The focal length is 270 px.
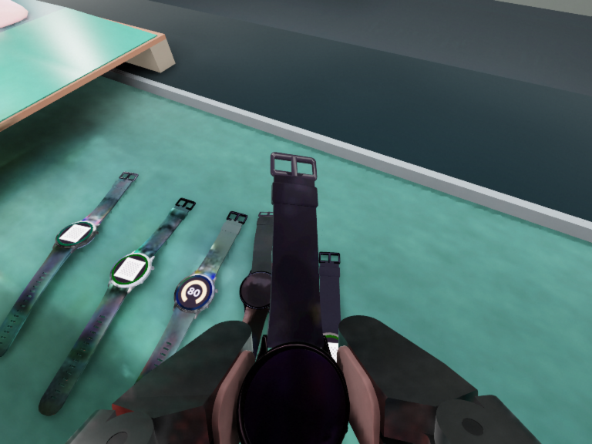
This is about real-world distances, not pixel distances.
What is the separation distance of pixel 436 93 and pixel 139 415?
565 millimetres

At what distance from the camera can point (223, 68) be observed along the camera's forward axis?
0.537 meters

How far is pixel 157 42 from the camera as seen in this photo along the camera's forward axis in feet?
1.646

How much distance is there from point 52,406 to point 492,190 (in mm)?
529

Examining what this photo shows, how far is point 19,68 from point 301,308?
24.49 inches

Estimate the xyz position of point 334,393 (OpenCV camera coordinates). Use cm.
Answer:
(1.5, 6.6, 10.6)

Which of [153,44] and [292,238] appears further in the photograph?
[153,44]

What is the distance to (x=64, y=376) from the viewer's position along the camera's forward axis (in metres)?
0.259

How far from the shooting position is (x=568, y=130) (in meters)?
0.417

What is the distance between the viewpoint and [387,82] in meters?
0.498

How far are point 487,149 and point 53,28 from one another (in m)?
0.799

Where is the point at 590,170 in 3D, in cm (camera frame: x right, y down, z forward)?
(39.8, -6.9, 37.1)

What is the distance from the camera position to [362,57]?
55.0cm

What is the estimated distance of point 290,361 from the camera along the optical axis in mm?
105

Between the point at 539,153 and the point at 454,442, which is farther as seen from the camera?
the point at 539,153

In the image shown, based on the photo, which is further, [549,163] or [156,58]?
[156,58]

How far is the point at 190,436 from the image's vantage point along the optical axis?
0.085m
